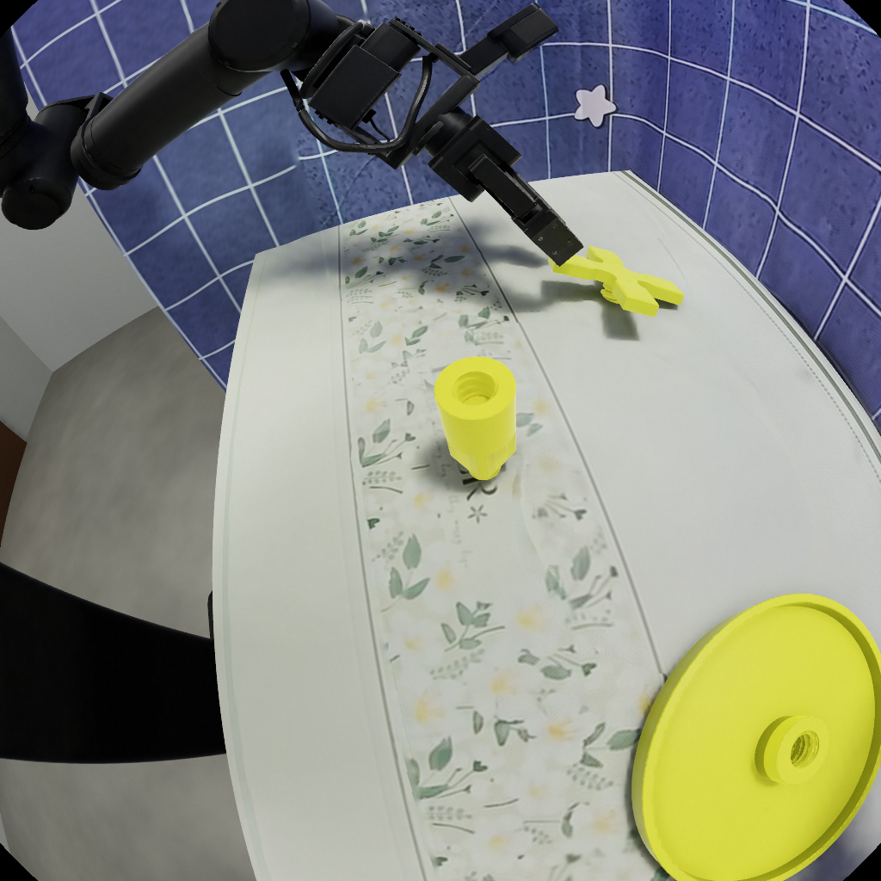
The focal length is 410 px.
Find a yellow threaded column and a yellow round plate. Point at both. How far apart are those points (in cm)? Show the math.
Yellow threaded column: at (471, 414), depth ≈ 19.5 cm
Yellow round plate: at (741, 717), depth ≈ 15.1 cm
Gap in the image plane ≈ 23.0 cm
Depth gap = 19.5 − 15.1 = 4.4 cm
Total distance = √(gap in the image plane² + depth gap²) = √(23.0² + 4.4²) = 23.4 cm
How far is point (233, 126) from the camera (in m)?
0.35
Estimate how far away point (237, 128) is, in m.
0.36
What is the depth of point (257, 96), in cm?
33.9
